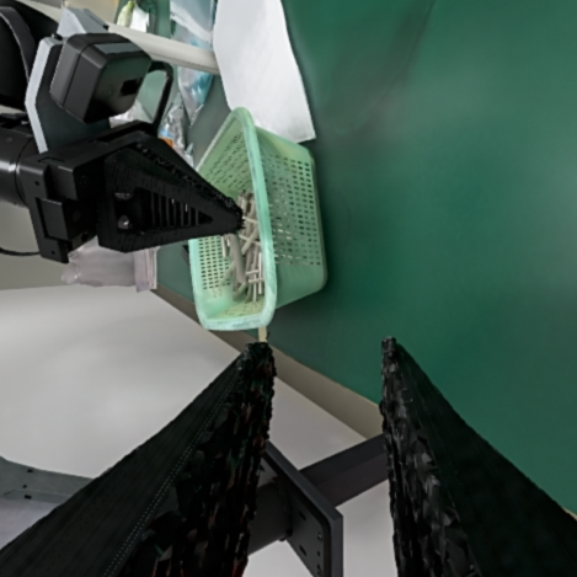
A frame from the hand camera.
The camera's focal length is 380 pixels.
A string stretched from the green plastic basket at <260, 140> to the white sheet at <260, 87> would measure 198mm.
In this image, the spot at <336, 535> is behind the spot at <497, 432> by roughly 201mm.
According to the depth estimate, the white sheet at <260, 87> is 517mm from the camera.
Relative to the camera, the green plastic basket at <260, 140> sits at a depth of 374mm.
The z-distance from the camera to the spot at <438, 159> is 263mm.
